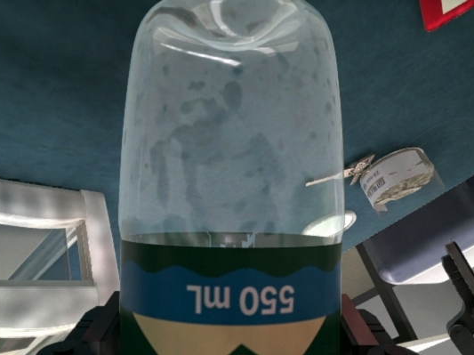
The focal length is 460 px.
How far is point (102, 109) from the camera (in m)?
0.233
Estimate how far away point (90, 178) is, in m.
0.278
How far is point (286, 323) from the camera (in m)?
0.110
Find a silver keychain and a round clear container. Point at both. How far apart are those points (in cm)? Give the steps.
Silver keychain: pixel (358, 165), depth ≈ 36.4 cm
Round clear container: pixel (381, 205), depth ≈ 37.7 cm
Offset in the image plane ≈ 3.9 cm
Depth offset = 37.7 - 36.4 = 1.3 cm
Distance = sqrt(offset in the image plane^2 + depth offset^2) = sqrt(3.9^2 + 1.3^2) = 4.1 cm
